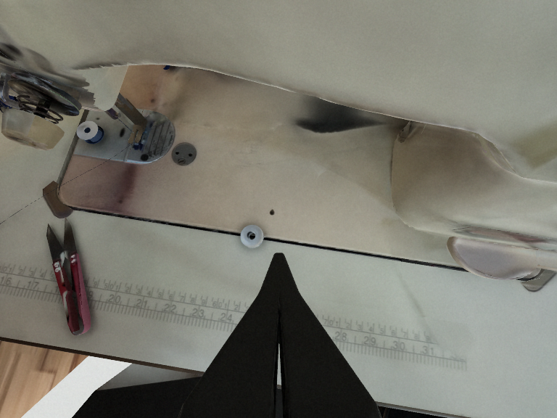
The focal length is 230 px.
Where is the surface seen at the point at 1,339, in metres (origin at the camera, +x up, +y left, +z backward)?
(-0.112, 0.237, -0.195)

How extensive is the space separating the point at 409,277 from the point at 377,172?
0.347 ft

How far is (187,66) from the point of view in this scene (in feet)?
0.268

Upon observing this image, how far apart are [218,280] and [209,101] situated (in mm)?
189

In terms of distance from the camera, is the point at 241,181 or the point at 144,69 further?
the point at 144,69

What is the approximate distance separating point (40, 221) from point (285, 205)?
9.24 inches

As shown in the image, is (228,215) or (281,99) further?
(281,99)

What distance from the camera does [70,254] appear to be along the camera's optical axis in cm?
20.8

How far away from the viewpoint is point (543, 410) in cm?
19.0

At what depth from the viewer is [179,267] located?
210 mm

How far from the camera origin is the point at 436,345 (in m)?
0.199

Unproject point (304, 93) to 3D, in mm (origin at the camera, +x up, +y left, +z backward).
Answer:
(41, -9, -82)

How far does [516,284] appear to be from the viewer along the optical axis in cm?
21.1

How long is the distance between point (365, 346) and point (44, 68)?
26.9 centimetres

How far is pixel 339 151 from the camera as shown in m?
0.239

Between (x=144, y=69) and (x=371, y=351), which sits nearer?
(x=371, y=351)

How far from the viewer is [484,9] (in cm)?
5.4
